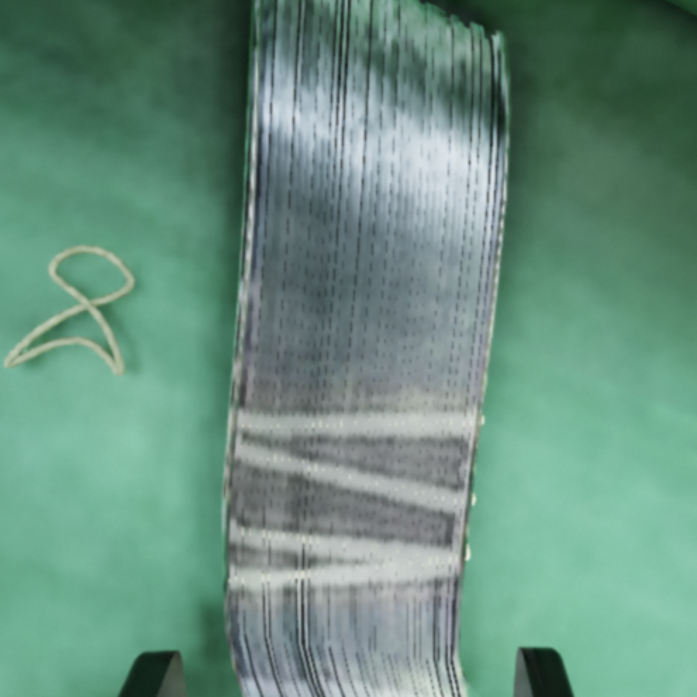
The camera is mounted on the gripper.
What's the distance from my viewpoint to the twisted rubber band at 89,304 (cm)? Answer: 11.5
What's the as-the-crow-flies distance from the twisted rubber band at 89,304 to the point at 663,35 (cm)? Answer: 10.4
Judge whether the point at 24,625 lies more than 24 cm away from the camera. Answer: no
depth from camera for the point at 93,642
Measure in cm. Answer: 14.5
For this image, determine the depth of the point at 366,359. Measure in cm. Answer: 10.6
